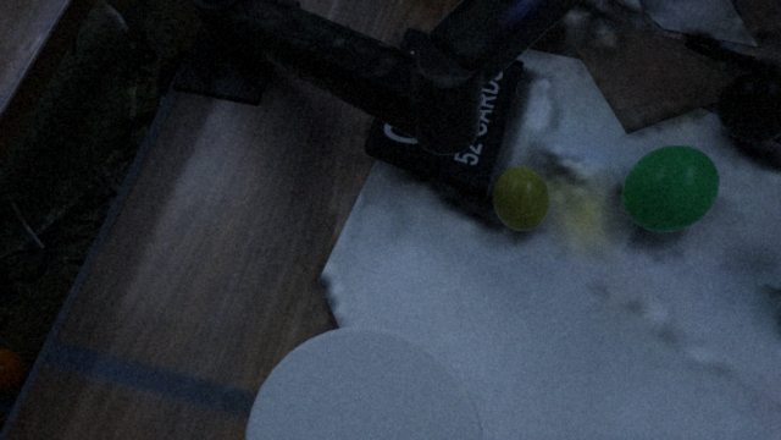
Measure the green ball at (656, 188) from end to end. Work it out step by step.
Actual size ≈ 6.7 cm
Endpoints: (622, 188), (718, 188)
Size in pixels = 718 - 622 = 96 px
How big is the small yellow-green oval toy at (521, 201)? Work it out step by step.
Actual size ≈ 4.8 cm
Endpoints: (521, 167), (521, 231)
Size in pixels = 231 - 167 = 64 px
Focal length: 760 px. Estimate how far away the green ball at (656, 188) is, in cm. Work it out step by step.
Distance = focal length × actual size / size in pixels = 760 × 6.7 / 96 = 53.0 cm
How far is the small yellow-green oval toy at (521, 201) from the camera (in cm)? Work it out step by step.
Distance = focal length × actual size / size in pixels = 760 × 4.8 / 64 = 57.0 cm
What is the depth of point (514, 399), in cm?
54.3
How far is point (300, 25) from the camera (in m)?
0.604
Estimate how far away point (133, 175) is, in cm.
66.3
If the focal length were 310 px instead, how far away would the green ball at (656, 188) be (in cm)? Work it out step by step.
Distance = focal length × actual size / size in pixels = 310 × 6.7 / 96 = 21.6 cm
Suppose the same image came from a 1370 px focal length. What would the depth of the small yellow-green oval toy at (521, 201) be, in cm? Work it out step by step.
Distance = focal length × actual size / size in pixels = 1370 × 4.8 / 64 = 102.8 cm
